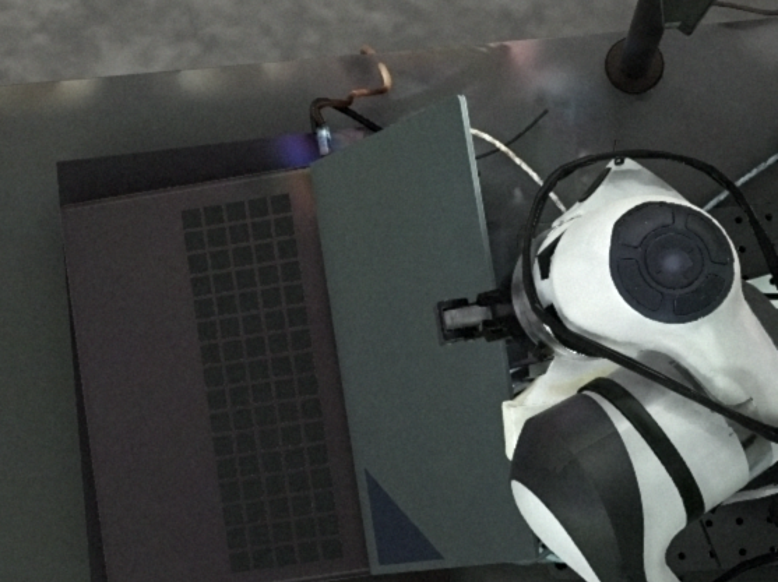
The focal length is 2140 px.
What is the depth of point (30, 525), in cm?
190.1
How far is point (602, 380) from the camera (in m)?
1.22
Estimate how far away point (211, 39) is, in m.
2.89
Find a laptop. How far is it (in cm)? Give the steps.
Pixel: (316, 323)
Edge pixels: (259, 173), (326, 581)
Span in the image = sqrt((326 - 259)**2 + (581 - 173)**2) = 413 px
True span ~ 33.9 cm
Depth = focal length * true span / span in the image = 2140 * 33.9 / 413 = 175.7 cm
